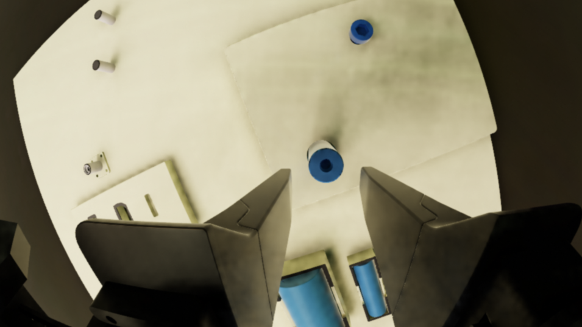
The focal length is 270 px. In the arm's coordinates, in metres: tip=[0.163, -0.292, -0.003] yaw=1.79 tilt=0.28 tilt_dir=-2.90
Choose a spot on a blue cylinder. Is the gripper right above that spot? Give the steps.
Blue cylinder: at (323, 159)
Spot straight below the gripper: (324, 174)
Gap right in the picture ≈ 0.000 m
Gap up in the picture ≈ 0.007 m
Picture right, in the arm's axes = (cos(yaw), sin(yaw)) = (cos(1.79), sin(1.79)) = (-0.217, 0.976)
Picture up, in the arm's axes = (-sin(yaw), cos(yaw)) = (-0.976, -0.217)
Move = gap right × picture right + gap up × picture up = 0.000 × (-0.217, 0.976) + 0.007 × (-0.976, -0.217) = (-0.007, -0.002) m
Goal = tip + move = (0.163, -0.292) + (-0.007, -0.002) = (0.156, -0.294) m
Length of the move = √((-0.007)² + (-0.002)²) = 0.007 m
Lined up (within 0.02 m)? 0.007 < 0.02, so yes
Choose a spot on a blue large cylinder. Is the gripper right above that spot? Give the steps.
Blue large cylinder: at (312, 300)
Spot straight below the gripper: (324, 174)
Gap right in the picture ≈ -0.006 m
Gap up in the picture ≈ -0.082 m
Picture right, in the arm's axes = (cos(yaw), sin(yaw)) = (cos(1.79), sin(1.79)) = (-0.217, 0.976)
Picture up, in the arm's axes = (-sin(yaw), cos(yaw)) = (-0.976, -0.217)
Move = gap right × picture right + gap up × picture up = -0.006 × (-0.217, 0.976) + (-0.082) × (-0.976, -0.217) = (0.081, 0.012) m
Goal = tip + move = (0.163, -0.292) + (0.081, 0.012) = (0.244, -0.280) m
Length of the move = √(0.081² + 0.012²) = 0.082 m
Lined up (within 0.02 m)? 0.082 ≥ 0.02, so no
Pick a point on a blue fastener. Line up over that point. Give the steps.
Blue fastener: at (361, 31)
Spot straight below the gripper: (324, 174)
Gap right in the picture ≈ 0.025 m
Gap up in the picture ≈ 0.073 m
Picture right, in the arm's axes = (cos(yaw), sin(yaw)) = (cos(1.79), sin(1.79)) = (-0.217, 0.976)
Picture up, in the arm's axes = (-sin(yaw), cos(yaw)) = (-0.976, -0.217)
Move = gap right × picture right + gap up × picture up = 0.025 × (-0.217, 0.976) + 0.073 × (-0.976, -0.217) = (-0.077, 0.009) m
Goal = tip + move = (0.163, -0.292) + (-0.077, 0.009) = (0.086, -0.283) m
Length of the move = √((-0.077)² + 0.009²) = 0.078 m
Lined up to begin with (within 0.02 m)? 0.078 ≥ 0.02, so no
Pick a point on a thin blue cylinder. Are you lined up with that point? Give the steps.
Thin blue cylinder: at (378, 302)
Spot straight below the gripper: (324, 174)
Gap right in the picture ≈ 0.041 m
Gap up in the picture ≈ -0.101 m
Picture right, in the arm's axes = (cos(yaw), sin(yaw)) = (cos(1.79), sin(1.79)) = (-0.217, 0.976)
Picture up, in the arm's axes = (-sin(yaw), cos(yaw)) = (-0.976, -0.217)
Move = gap right × picture right + gap up × picture up = 0.041 × (-0.217, 0.976) + (-0.101) × (-0.976, -0.217) = (0.090, 0.062) m
Goal = tip + move = (0.163, -0.292) + (0.090, 0.062) = (0.253, -0.230) m
Length of the move = √(0.090² + 0.062²) = 0.109 m
Lined up (within 0.02 m)? 0.109 ≥ 0.02, so no
